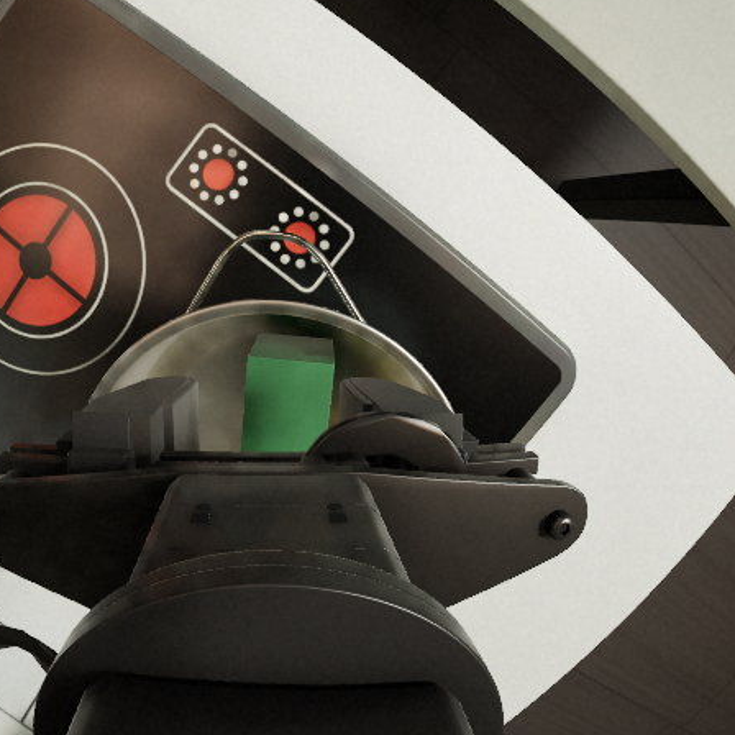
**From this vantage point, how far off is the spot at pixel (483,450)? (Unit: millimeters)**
116

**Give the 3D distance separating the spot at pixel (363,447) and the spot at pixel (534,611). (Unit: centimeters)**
21.1

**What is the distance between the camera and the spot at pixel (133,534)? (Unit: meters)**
0.084

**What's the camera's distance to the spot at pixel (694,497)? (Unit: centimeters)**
25.8

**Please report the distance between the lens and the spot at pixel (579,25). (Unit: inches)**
12.2

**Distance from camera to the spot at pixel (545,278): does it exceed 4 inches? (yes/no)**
Yes.

